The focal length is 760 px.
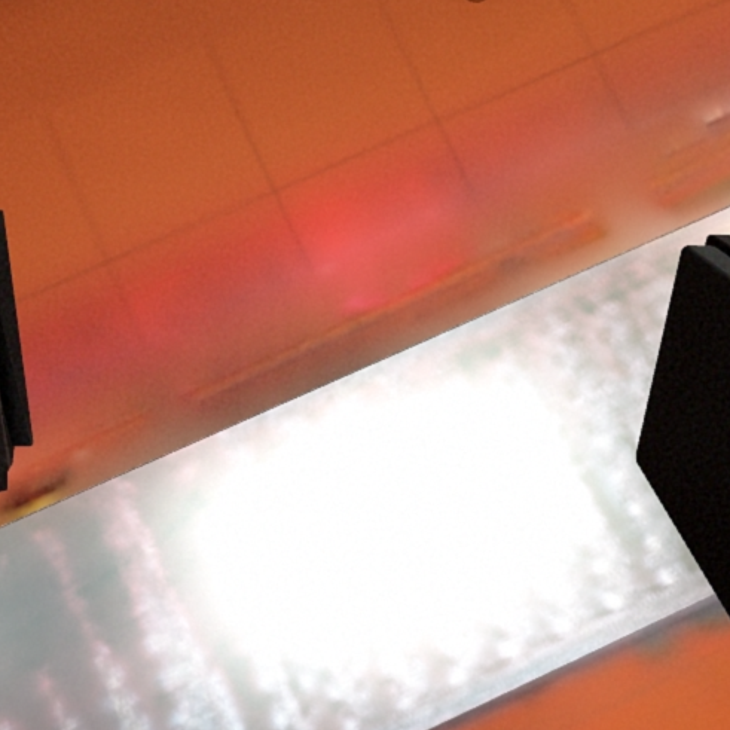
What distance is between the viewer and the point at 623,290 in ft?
2.089

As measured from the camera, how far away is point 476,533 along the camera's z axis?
61.5 cm

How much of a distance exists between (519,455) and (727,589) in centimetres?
56.4

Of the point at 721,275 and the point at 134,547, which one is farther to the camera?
the point at 134,547

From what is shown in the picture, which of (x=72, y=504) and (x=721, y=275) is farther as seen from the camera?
(x=72, y=504)

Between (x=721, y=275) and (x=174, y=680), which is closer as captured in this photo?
(x=721, y=275)

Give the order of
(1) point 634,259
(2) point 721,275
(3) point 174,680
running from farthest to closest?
(1) point 634,259, (3) point 174,680, (2) point 721,275

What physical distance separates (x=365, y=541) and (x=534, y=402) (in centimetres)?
18.0

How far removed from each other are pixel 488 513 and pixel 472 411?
3.31 inches

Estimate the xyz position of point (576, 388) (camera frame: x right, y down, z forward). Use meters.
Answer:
(0.175, 0.020, 0.628)

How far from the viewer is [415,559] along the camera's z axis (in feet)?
2.007

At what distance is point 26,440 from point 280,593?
54.9cm

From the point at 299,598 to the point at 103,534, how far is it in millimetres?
165

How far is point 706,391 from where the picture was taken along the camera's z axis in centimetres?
7.4

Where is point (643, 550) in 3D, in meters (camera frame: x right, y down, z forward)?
(0.226, 0.151, 0.616)

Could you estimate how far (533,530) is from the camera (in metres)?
0.616

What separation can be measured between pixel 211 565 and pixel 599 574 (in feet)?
1.026

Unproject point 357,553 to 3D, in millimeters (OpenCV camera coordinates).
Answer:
(-6, 152, 611)

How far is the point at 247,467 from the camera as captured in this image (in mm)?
616

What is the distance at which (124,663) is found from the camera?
599 millimetres

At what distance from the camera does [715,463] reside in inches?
2.80

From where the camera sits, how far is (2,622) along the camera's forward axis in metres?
0.600

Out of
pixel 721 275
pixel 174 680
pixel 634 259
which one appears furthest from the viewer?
pixel 634 259
